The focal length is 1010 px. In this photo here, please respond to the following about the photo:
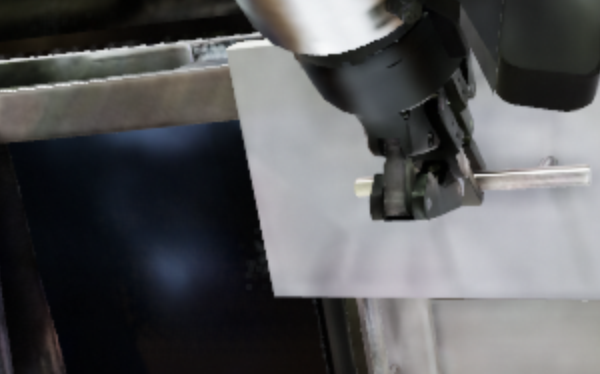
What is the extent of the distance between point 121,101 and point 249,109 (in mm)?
133

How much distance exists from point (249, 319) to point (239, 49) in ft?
0.857

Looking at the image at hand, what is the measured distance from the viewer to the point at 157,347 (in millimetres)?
830

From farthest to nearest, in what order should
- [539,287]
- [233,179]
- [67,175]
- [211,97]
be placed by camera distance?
[67,175], [233,179], [211,97], [539,287]

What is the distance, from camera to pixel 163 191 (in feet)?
2.542

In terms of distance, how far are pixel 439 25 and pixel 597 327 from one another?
1.295ft

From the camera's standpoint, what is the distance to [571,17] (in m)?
0.350

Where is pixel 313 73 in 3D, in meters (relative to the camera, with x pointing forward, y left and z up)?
(0.416, -0.005, 0.047)

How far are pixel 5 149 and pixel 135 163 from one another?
3.84 inches

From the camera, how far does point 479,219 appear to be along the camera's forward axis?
0.577 m

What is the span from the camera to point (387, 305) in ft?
2.526

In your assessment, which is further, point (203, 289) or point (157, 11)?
point (203, 289)

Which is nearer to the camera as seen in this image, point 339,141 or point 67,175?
point 339,141

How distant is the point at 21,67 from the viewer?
0.784 metres

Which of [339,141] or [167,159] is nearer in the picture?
[339,141]

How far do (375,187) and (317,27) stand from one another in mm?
107

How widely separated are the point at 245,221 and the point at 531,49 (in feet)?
1.425

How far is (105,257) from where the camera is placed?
2.683 ft

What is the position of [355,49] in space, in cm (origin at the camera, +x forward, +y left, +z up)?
(38.8, -2.1, 5.3)

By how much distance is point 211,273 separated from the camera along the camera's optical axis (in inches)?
30.87

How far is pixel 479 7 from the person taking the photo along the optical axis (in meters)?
0.362

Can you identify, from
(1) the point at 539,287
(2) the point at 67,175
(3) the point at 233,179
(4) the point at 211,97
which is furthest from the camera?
(2) the point at 67,175

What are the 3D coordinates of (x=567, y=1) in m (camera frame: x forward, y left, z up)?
(0.354, -0.094, 0.065)
